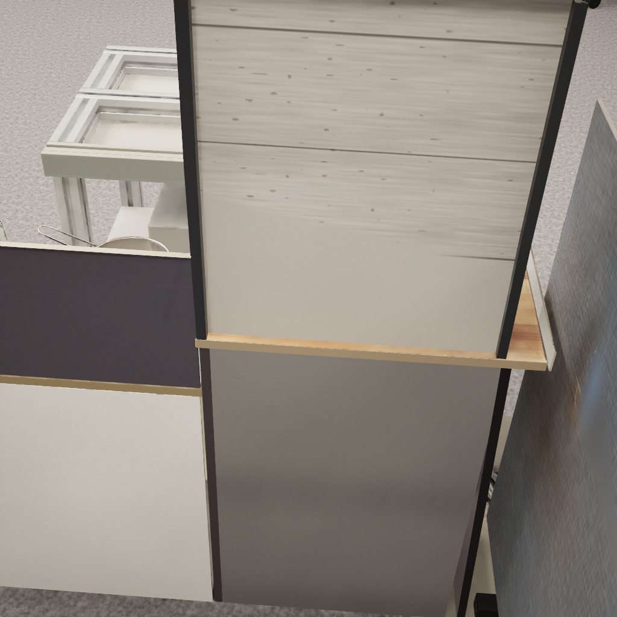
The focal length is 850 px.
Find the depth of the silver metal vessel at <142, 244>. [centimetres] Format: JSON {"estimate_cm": 99.5}
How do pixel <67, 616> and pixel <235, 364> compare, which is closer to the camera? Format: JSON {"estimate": "pixel <235, 364>"}
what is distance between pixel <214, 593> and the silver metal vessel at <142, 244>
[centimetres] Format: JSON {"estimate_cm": 56.4}
